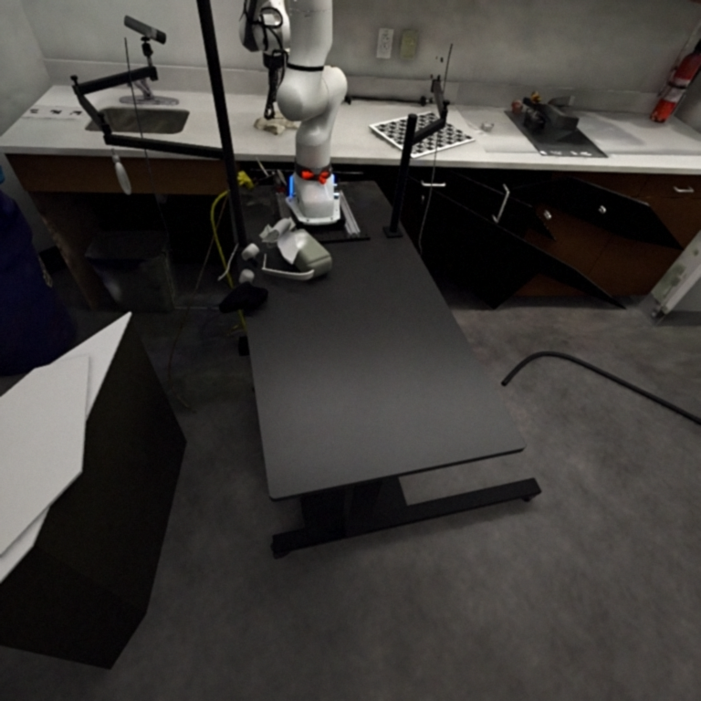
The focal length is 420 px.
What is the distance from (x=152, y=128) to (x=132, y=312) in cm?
89.7

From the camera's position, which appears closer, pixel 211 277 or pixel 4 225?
pixel 4 225

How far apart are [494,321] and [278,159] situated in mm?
1436

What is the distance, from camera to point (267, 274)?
1.253 meters

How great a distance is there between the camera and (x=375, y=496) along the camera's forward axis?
1.226m

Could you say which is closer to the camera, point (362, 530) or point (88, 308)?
point (362, 530)

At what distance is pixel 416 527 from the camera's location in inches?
62.52

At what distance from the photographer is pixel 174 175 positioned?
1.683 meters

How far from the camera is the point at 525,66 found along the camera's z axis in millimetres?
2044

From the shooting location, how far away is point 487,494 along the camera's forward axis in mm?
1590

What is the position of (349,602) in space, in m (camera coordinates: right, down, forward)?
(-0.005, 0.849, 1.408)

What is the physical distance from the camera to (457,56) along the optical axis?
1986 millimetres

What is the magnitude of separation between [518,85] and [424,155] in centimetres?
84.5

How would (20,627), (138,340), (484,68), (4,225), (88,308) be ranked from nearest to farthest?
1. (20,627)
2. (138,340)
3. (4,225)
4. (484,68)
5. (88,308)

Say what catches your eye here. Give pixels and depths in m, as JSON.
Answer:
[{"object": "paper", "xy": [33, 112], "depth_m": 1.713}, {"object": "red cylinder", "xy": [673, 89], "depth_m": 2.075}, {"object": "waste bin", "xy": [137, 253], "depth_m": 2.157}, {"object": "dark grey block", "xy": [551, 114], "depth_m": 1.822}, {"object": "dark panel", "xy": [550, 136], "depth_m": 1.951}]

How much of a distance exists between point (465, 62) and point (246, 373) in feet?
5.987

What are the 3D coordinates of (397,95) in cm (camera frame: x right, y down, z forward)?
(23.3, -126.6, 207.8)

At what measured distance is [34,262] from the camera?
68.57 inches
